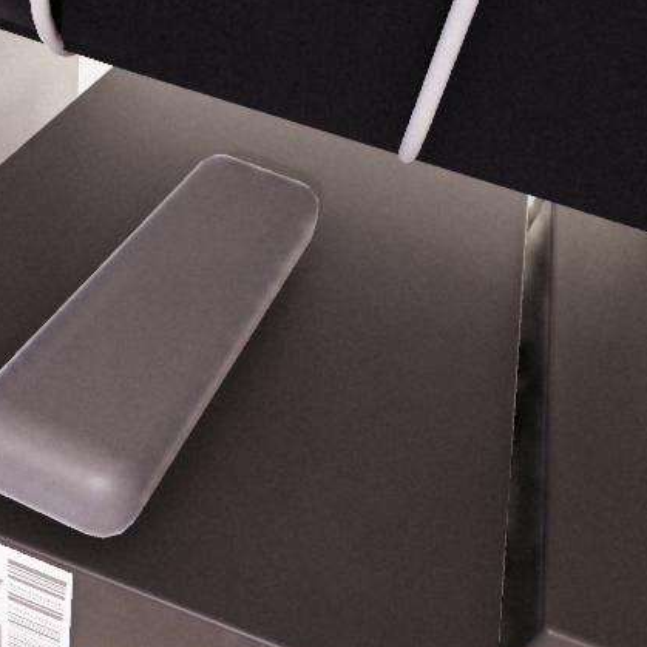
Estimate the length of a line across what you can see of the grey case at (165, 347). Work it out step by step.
Real size ~ 5.1 cm
Endpoints: (76, 291), (221, 382)
Apparent size = sqrt((221 - 76)**2 + (382 - 291)**2) = 171 px
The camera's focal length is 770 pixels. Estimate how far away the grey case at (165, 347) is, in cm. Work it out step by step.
Distance = focal length * real size / apparent size = 770 * 5.1 / 171 = 23.0 cm
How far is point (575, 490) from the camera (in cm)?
23.4
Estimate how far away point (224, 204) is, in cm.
27.3
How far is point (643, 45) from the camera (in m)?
0.085
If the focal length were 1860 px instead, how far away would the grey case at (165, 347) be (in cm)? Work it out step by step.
Distance = focal length * real size / apparent size = 1860 * 5.1 / 171 = 55.5 cm
